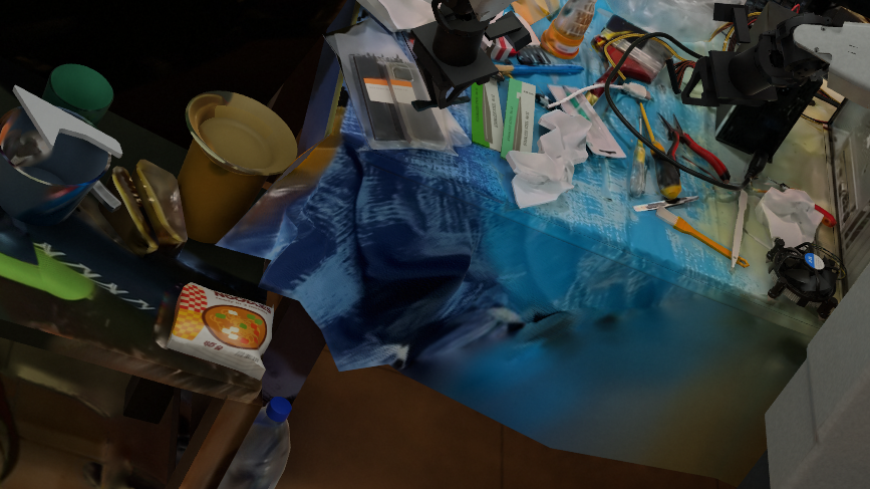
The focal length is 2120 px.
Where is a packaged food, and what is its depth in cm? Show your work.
Position in the image: (165, 217)
Edges: (147, 160), (181, 251)
Span in the image = √((181 − 147)² + (251 − 160)²) = 97 px
Physical span ≈ 12.8 cm
Depth = focal length × physical span / span in the image = 2120 × 12.8 / 97 = 279.8 cm
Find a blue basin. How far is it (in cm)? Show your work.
Position in the image: (51, 187)
Edges: (21, 221), (72, 111)
Span in the image = √((72 − 21)² + (221 − 111)²) = 121 px
Physical span ≈ 15.4 cm
Depth = focal length × physical span / span in the image = 2120 × 15.4 / 121 = 269.8 cm
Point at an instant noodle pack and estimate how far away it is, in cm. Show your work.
Position in the image: (231, 343)
Edges: (174, 317), (269, 343)
Span in the image = √((269 − 174)² + (343 − 317)²) = 98 px
Physical span ≈ 12.9 cm
Depth = focal length × physical span / span in the image = 2120 × 12.9 / 98 = 279.1 cm
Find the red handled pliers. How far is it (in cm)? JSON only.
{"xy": [717, 167], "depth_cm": 291.3}
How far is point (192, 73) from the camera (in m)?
2.908
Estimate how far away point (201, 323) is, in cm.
265.4
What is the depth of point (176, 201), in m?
2.761
